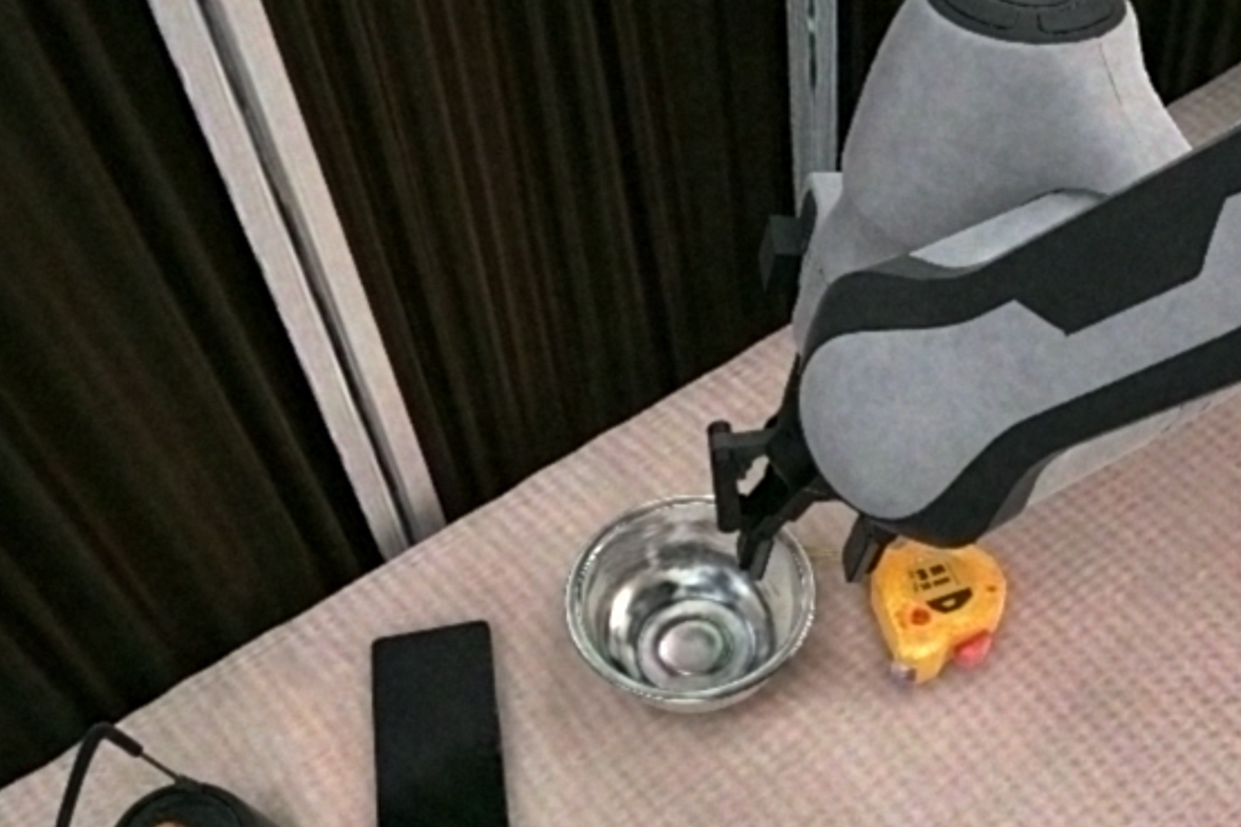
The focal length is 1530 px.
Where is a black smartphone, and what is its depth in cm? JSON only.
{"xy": [426, 769], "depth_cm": 83.8}
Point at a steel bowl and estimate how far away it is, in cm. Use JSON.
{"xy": [639, 630], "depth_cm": 87.8}
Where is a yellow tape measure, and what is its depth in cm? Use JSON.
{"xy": [950, 608], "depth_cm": 82.6}
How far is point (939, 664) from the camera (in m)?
0.832
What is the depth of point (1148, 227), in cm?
40.3
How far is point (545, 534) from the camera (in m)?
0.926
